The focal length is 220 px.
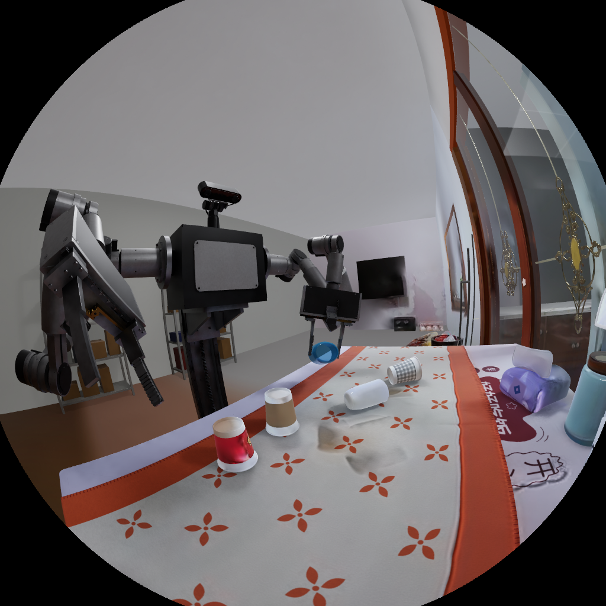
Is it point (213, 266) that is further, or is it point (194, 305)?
point (213, 266)

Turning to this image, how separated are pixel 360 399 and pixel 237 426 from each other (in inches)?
10.53

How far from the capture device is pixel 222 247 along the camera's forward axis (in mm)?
609

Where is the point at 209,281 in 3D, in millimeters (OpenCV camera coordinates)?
(-257, -58, 576)

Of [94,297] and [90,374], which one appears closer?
[90,374]

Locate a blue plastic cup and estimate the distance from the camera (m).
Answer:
(329, 355), 0.560 m

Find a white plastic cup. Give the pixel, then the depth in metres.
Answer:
(362, 395), 0.453 metres

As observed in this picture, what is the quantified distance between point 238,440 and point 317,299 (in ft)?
1.292

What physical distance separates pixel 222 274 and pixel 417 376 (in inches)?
24.61

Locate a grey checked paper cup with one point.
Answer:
(403, 371)

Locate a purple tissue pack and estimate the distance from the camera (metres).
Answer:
[536, 367], 0.277 metres

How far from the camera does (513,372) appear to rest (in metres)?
0.337

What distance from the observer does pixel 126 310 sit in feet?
0.658

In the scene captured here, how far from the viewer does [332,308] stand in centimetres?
58.7

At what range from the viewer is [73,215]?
0.120 meters

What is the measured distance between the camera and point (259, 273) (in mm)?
718

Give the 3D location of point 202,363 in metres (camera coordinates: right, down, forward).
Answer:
(-0.411, 0.245, 0.827)

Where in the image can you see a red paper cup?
(232, 458)

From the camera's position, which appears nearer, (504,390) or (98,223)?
(98,223)

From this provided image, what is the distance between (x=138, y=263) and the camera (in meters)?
0.465

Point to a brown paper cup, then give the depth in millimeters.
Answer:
[280, 425], 394 millimeters

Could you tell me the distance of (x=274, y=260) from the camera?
0.837 metres
